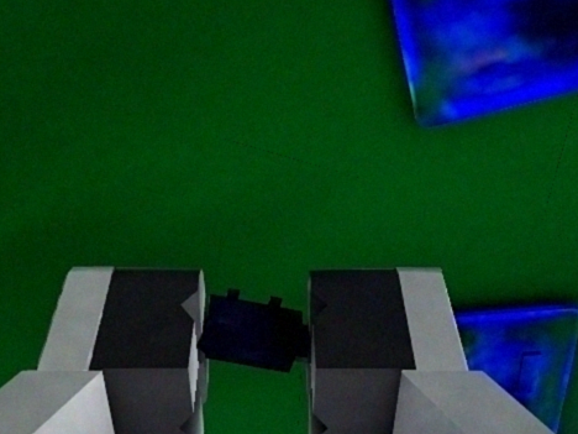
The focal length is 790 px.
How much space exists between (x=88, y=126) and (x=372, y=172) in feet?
0.153

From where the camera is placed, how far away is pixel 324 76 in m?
0.121

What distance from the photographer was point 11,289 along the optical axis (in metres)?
0.144

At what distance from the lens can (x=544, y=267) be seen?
0.146m

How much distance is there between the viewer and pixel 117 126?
0.125 m

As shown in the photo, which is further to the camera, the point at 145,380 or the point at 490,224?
the point at 490,224

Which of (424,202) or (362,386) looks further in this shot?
(424,202)

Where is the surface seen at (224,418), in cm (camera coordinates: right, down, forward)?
(-1.4, 4.3, 16.8)

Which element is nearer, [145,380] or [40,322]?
[145,380]

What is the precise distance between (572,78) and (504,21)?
0.59 inches

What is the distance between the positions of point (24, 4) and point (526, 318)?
0.103 m

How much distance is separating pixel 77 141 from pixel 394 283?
0.212 feet

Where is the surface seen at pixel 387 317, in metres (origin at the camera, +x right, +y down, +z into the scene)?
(0.010, 0.010, 0.080)

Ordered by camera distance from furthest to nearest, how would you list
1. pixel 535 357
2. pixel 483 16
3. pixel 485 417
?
pixel 535 357
pixel 483 16
pixel 485 417

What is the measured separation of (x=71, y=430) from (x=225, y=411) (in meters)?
0.097

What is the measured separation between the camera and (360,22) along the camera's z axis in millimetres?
117

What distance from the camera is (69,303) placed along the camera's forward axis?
81mm

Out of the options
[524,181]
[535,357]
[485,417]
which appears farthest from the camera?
[535,357]

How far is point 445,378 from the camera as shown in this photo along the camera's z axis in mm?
73

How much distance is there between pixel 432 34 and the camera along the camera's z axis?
0.378 ft

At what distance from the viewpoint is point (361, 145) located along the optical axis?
0.129 m

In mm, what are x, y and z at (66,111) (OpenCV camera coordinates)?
(-35, -16, 123)
